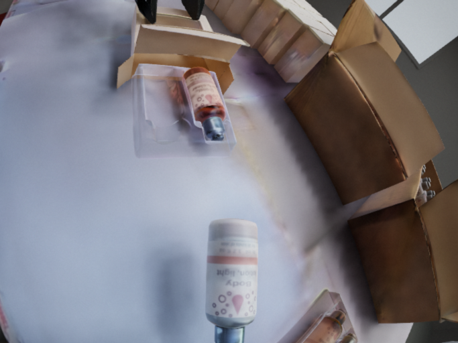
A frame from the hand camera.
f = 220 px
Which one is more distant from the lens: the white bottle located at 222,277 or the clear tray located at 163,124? The clear tray
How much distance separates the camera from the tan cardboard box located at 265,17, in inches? 9.6 in
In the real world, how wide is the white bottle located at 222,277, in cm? 2.8 cm
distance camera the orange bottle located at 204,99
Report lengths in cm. 17.2 cm
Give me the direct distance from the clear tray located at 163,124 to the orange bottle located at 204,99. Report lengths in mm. 41 mm
